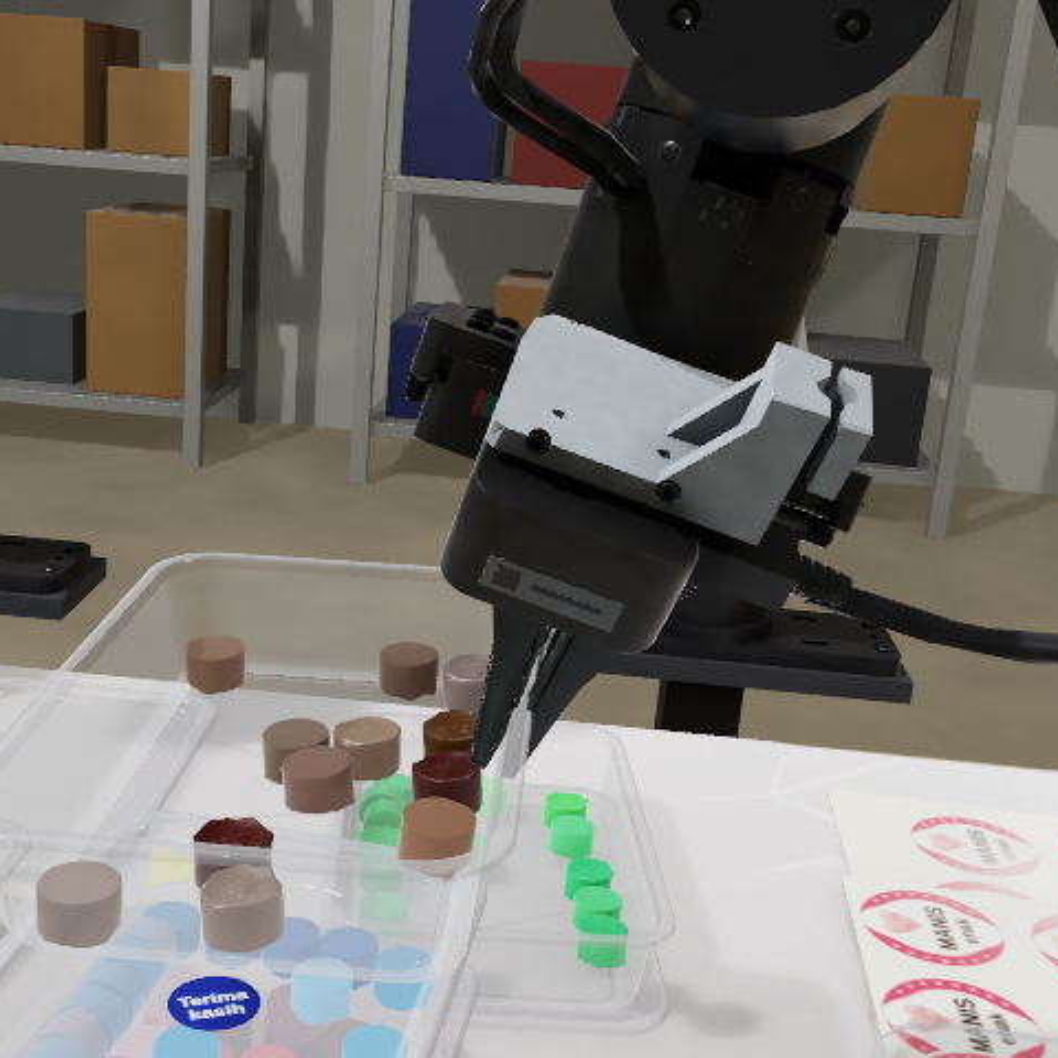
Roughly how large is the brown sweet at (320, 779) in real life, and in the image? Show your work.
True size ≈ 1.7 cm
Opposite edges: (284, 783), (352, 776)
Size in pixels = sqrt((352 - 284)^2 + (783 - 776)^2) = 68 px
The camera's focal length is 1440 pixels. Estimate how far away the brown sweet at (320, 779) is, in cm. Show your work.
Distance from the camera = focal length * true size / size in pixels = 1440 * 1.7 / 68 = 36.0 cm
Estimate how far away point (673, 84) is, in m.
0.232
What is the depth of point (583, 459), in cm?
24.9
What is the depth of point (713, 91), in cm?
23.1
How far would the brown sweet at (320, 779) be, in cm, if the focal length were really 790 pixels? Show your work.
Distance from the camera = focal length * true size / size in pixels = 790 * 1.7 / 68 = 19.8 cm
